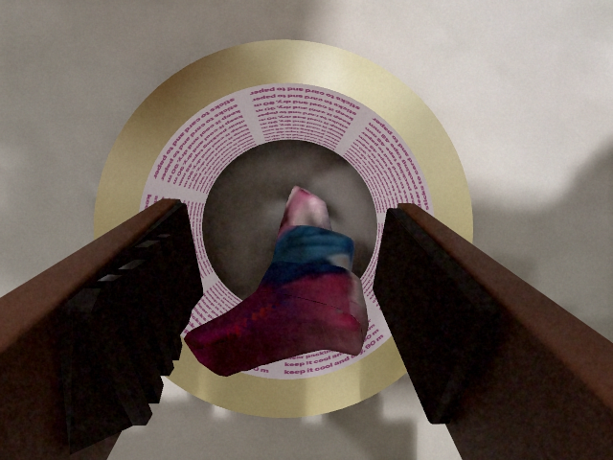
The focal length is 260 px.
Quick one: depth of point column 178, row 161? -> 80 millimeters
Would you say point column 315, row 52 sits under 47 millimeters away from the camera? Answer yes or no. -> no
Depth order question: does point column 369, row 174 come after point column 124, row 208 going away from the camera? Answer yes or no. -> yes
